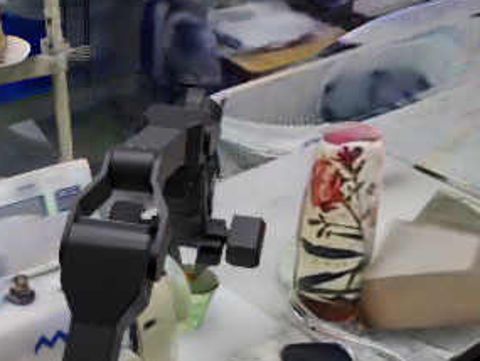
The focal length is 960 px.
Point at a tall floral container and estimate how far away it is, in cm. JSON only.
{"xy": [336, 242], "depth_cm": 113.8}
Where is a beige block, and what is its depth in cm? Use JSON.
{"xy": [411, 284], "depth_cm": 116.7}
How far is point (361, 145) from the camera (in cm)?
107.5
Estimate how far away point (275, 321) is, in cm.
122.1
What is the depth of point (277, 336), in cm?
119.5
